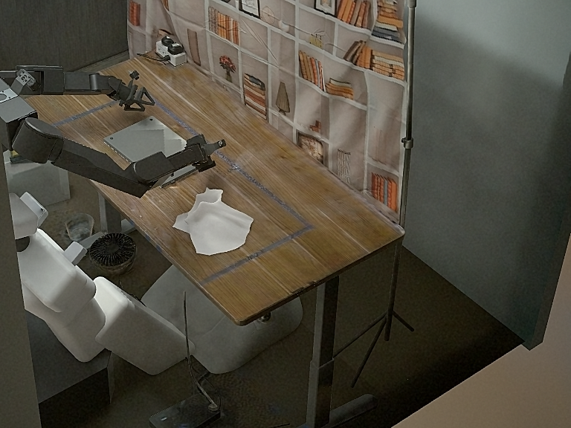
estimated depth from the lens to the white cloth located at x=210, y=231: 4.41 metres
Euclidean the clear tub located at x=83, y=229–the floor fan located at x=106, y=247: 0.25 metres
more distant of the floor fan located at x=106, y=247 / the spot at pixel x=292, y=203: The floor fan located at x=106, y=247
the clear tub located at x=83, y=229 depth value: 5.74 metres
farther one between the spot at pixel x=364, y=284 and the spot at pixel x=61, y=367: The spot at pixel x=364, y=284
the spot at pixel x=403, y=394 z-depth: 5.06 metres
